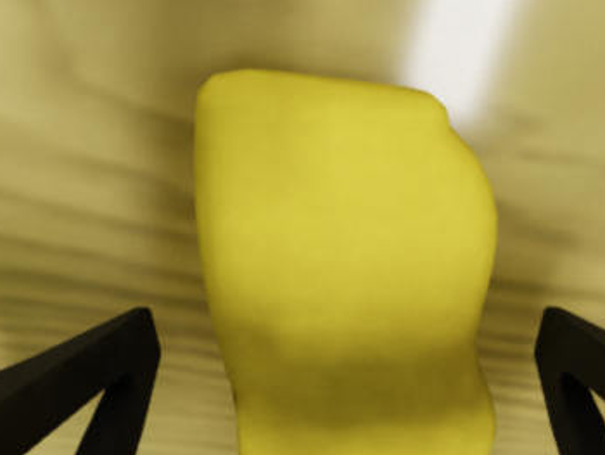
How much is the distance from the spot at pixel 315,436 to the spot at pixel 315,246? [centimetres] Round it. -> 6 cm
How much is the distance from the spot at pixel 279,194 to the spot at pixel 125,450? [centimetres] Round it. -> 6 cm
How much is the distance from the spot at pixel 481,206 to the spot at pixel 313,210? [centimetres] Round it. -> 3 cm
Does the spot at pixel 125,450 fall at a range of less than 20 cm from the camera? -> yes
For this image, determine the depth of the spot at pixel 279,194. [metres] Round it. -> 0.08 m
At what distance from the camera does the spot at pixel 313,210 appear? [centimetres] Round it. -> 8 cm
